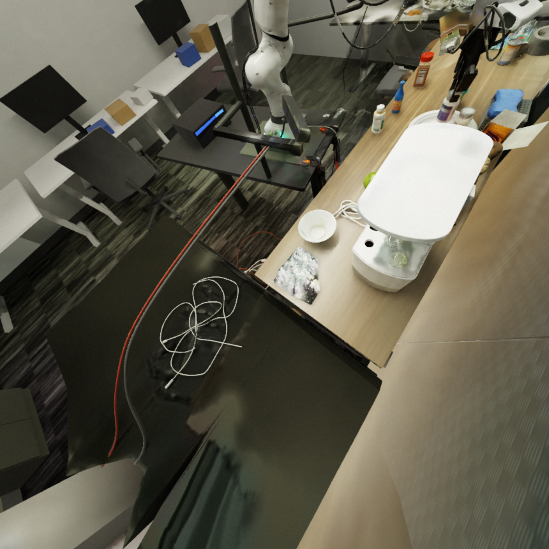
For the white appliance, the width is 15.1cm.
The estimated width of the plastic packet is 13.7cm.
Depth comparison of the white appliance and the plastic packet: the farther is the plastic packet.
